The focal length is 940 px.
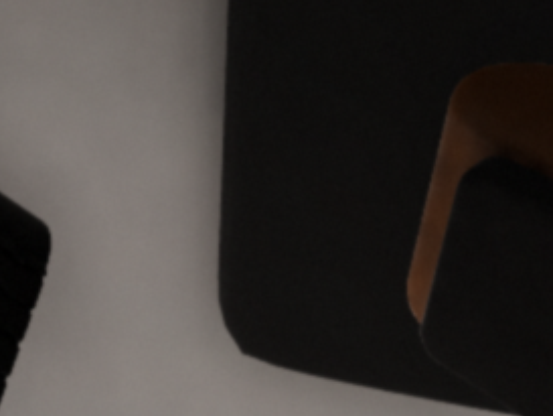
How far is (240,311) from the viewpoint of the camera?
12.7cm

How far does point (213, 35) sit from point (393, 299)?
4.2cm

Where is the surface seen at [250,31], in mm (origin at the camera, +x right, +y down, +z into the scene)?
(-3, -20, 106)

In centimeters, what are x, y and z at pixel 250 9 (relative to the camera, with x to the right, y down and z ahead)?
(-0.3, -2.2, 10.5)

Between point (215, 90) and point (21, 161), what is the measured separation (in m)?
0.027

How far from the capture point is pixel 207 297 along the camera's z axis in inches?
5.19

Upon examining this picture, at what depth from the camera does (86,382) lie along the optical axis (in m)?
0.140

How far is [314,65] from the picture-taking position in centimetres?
10.9

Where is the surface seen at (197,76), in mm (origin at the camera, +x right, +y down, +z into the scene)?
(-10, -16, 114)

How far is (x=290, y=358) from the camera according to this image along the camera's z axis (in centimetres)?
13.2

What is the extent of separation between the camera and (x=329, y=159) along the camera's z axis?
0.379 ft

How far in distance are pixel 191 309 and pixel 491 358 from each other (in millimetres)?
57

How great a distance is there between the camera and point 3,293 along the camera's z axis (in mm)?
91

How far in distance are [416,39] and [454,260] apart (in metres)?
0.034

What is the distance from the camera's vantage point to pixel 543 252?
76mm

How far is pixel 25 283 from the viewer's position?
9.2 centimetres

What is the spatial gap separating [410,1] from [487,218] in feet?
0.117
